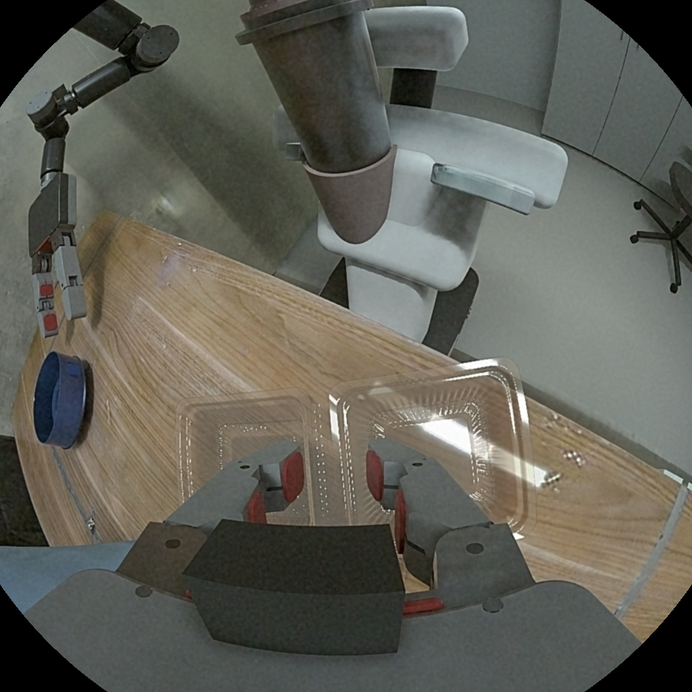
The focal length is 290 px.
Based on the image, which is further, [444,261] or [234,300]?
[444,261]

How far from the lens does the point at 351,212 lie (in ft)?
1.439

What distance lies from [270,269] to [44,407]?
116.0 cm

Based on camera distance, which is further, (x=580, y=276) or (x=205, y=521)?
(x=580, y=276)

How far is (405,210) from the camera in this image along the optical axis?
43.0 centimetres

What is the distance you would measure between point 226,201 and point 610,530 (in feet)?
4.181

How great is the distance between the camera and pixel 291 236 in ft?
4.462

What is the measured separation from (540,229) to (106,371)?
5.505ft

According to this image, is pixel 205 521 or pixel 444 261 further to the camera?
pixel 444 261

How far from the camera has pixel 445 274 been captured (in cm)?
46.8

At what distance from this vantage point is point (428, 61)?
24.0 centimetres

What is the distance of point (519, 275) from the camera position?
3.620 ft

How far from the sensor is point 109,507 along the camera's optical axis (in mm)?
265

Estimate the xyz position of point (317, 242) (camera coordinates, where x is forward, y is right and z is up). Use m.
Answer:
(1.400, -0.142, 0.522)

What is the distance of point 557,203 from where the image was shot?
115.6 cm

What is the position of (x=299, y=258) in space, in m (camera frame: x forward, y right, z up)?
(1.397, -0.236, 0.439)

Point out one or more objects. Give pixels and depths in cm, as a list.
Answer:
- blue pitcher lid (69, 398): 27.5 cm

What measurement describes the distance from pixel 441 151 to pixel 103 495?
696 mm
